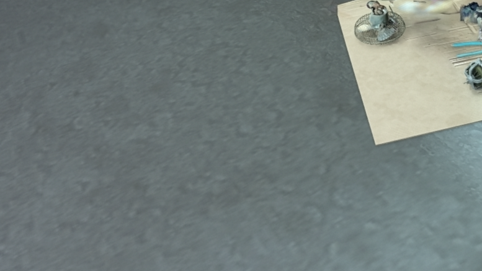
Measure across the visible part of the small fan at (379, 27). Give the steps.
Real size: about 18.2 cm
Edges: (370, 43), (391, 8)
Size in pixels = sqrt((391 - 370)^2 + (43 - 8)^2) = 41 px
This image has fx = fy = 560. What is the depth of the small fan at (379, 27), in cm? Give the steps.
Depth = focal length * real size / size in pixels = 560 * 18.2 / 41 = 248.6 cm
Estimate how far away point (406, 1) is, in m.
2.74
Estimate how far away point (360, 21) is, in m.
2.63
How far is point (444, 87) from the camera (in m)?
2.18
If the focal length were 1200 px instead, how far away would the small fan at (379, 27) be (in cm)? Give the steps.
Depth = focal length * real size / size in pixels = 1200 * 18.2 / 41 = 532.7 cm
